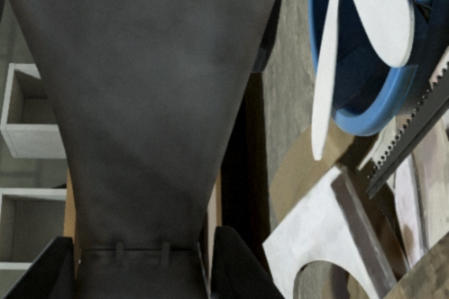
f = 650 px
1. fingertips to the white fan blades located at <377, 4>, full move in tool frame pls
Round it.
Shift 16 centimetres to the right, 11 centimetres down and 37 centimetres forward.
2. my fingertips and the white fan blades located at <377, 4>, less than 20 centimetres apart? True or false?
False.
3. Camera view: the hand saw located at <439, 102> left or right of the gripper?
Pretty sure it's right.
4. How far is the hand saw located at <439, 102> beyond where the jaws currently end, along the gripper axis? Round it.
14 centimetres from the fingertips.
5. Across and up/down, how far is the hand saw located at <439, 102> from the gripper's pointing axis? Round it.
The sideways and vertical offset from the gripper's axis to the hand saw located at <439, 102> is 11 centimetres to the right and 5 centimetres down.
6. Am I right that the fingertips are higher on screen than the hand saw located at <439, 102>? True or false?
False.
